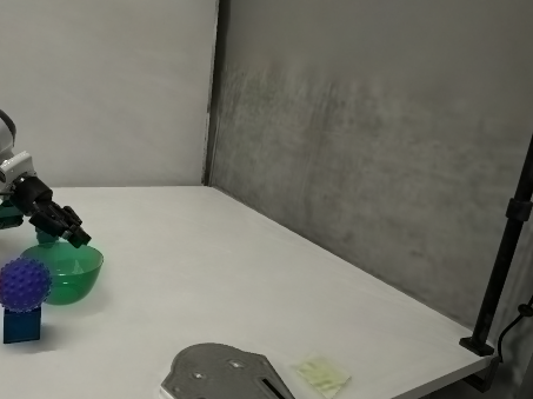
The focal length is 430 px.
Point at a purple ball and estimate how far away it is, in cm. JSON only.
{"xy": [20, 287], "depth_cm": 64.7}
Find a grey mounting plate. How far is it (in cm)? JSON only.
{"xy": [218, 386], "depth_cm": 63.2}
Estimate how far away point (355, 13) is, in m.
1.19
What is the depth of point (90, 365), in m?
0.67
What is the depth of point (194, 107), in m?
1.72
